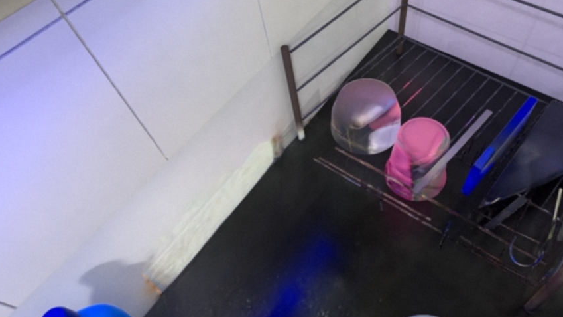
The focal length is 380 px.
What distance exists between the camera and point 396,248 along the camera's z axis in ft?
1.822

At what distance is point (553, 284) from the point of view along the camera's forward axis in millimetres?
417

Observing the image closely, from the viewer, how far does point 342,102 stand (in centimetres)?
56.6

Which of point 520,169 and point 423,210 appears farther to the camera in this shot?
point 423,210

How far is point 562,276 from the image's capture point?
15.75 inches

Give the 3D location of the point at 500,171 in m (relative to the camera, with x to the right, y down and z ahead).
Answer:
(0.352, 0.021, 0.595)

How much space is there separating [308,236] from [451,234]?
21.3 centimetres

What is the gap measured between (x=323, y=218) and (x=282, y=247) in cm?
7.9

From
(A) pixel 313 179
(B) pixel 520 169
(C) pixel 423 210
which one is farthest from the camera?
(A) pixel 313 179

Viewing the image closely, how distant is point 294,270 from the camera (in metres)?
0.563

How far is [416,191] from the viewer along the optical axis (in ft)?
1.356

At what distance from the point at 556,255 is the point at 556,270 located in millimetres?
72

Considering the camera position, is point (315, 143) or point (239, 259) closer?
point (239, 259)

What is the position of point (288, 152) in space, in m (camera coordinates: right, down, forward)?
(0.013, -0.011, 0.683)

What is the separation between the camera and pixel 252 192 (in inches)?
25.53

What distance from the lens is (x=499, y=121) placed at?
64.8cm

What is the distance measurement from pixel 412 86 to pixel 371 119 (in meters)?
0.233
